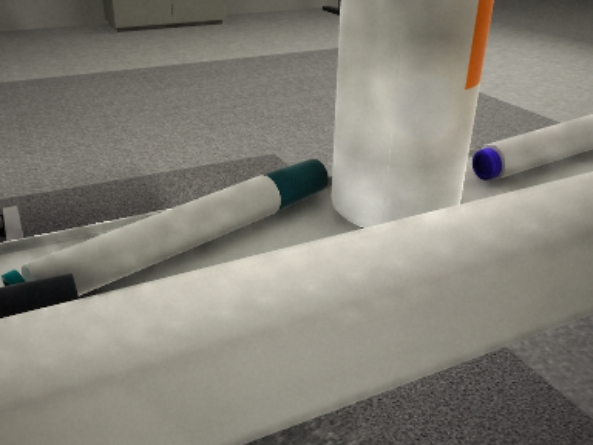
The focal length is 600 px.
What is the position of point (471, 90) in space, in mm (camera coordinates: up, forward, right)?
(45, 206, 60)

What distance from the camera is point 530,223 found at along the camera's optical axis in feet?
0.633

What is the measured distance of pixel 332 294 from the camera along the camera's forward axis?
163mm

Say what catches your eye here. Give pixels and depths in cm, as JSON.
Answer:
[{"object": "blue capped marker", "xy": [565, 142], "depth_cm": 28.1}, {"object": "teal capped marker", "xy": [193, 223], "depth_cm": 20.7}]

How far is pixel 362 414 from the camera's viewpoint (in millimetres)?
1182

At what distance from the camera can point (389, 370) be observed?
188mm

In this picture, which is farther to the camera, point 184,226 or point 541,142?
point 541,142

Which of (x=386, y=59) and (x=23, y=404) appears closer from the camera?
(x=23, y=404)

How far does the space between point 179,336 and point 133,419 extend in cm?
2.5

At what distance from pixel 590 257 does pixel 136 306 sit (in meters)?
0.157

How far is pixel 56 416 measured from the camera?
138 millimetres

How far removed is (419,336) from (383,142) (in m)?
0.067

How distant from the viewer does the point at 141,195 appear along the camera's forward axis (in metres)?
2.036

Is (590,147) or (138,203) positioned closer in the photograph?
(590,147)

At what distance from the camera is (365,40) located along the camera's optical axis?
0.197 meters

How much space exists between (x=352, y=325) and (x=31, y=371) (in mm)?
85

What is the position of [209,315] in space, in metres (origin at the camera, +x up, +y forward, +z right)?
(-0.024, 0.149, -0.022)

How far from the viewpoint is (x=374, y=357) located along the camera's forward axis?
0.596 ft
